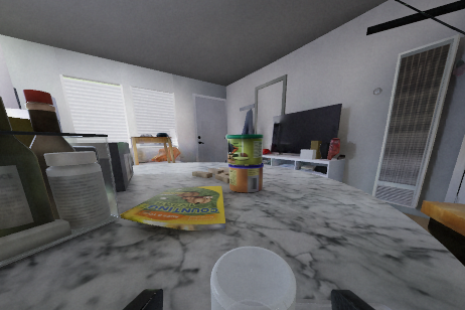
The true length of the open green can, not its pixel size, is 8.0 centimetres.
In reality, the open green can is 5.5 centimetres wide.
